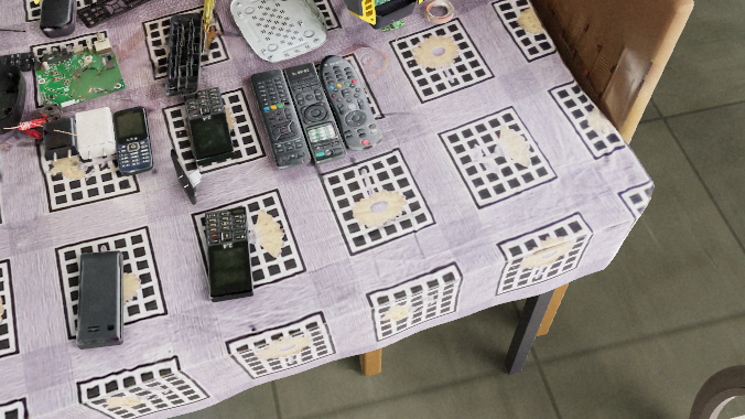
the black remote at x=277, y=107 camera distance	45.8 inches
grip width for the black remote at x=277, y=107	1.9 inches
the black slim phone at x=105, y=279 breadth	2.2 inches
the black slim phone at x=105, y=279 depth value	40.0 inches
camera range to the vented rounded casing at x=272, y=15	51.1 inches
